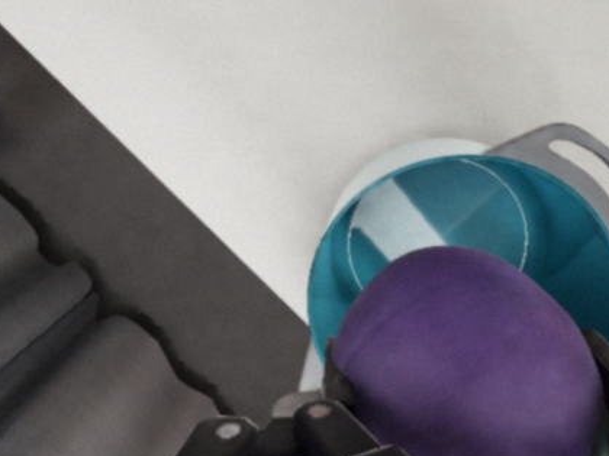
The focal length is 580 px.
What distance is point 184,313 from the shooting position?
3.804 feet

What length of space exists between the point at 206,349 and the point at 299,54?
0.984 m

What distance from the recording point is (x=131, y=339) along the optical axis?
1.056 metres

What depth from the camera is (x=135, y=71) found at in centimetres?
27.9

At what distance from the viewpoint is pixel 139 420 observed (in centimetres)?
96.1

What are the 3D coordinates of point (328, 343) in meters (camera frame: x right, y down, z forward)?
(0.006, 0.031, 0.154)

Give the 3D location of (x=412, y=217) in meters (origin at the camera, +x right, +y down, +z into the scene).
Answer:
(0.053, -0.005, 0.283)

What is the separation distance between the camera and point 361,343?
0.136 m

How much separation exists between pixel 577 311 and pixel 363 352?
5.52 inches

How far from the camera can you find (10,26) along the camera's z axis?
0.916ft

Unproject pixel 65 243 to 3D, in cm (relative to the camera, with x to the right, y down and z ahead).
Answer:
(-47.0, 3.2, 114.6)

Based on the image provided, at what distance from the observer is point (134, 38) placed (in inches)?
10.83

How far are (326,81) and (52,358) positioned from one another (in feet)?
2.799

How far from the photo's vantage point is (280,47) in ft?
0.884

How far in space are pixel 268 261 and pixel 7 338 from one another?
69.5 centimetres

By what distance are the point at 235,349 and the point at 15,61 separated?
2.233 ft

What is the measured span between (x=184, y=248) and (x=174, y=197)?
101mm

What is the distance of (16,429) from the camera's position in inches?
29.99
